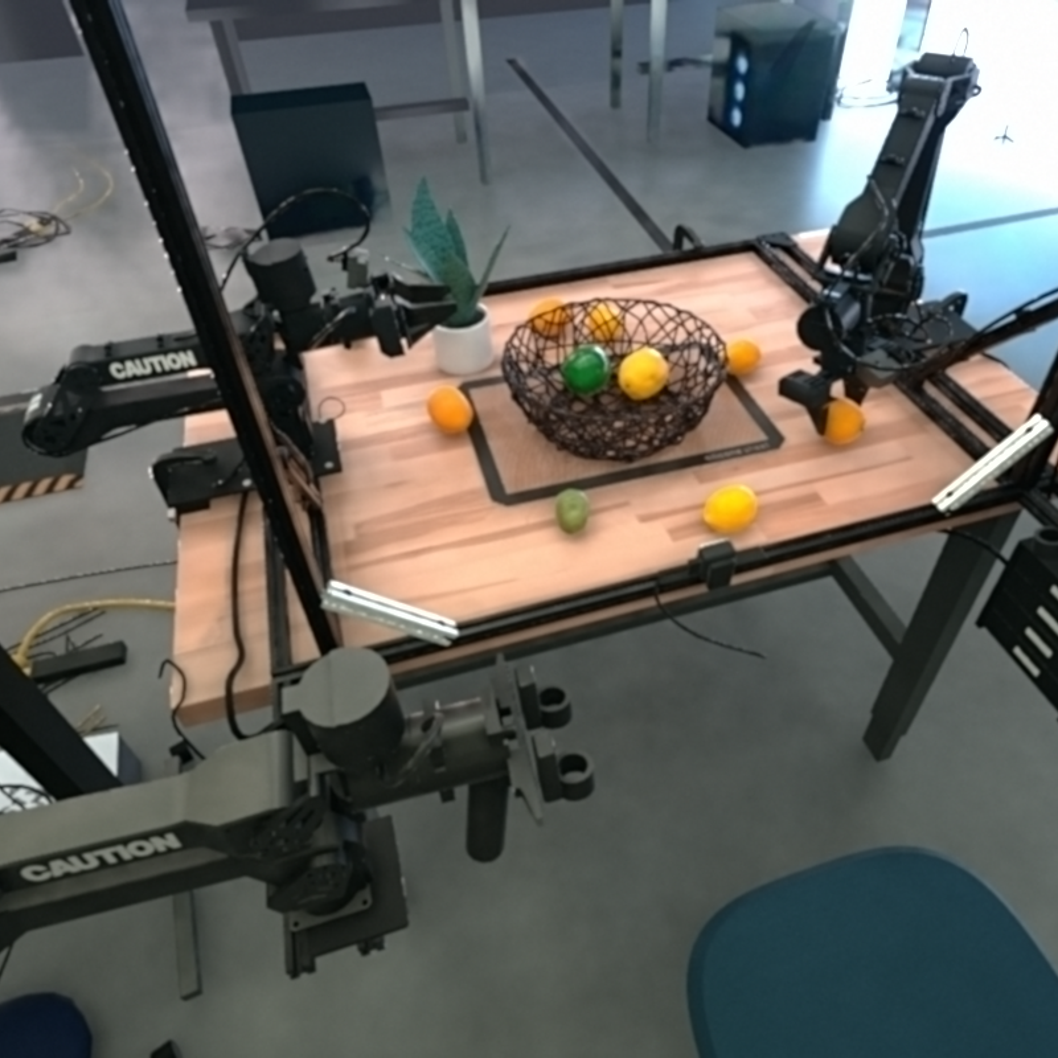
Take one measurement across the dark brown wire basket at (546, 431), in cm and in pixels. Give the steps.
True size ≈ 28.7 cm
Edges: (501, 369), (717, 389)
Size in the image = √((717 - 501)² + (389 - 369)²) = 217 px
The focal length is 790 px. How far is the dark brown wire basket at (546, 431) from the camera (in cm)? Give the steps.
Distance = focal length · true size / size in the image = 790 · 28.7 / 217 = 104.5 cm
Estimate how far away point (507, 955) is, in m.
1.415
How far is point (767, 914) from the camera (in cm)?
98.8
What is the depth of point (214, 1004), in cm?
136.7
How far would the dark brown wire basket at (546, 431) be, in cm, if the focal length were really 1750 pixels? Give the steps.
Distance = focal length · true size / size in the image = 1750 · 28.7 / 217 = 231.5 cm
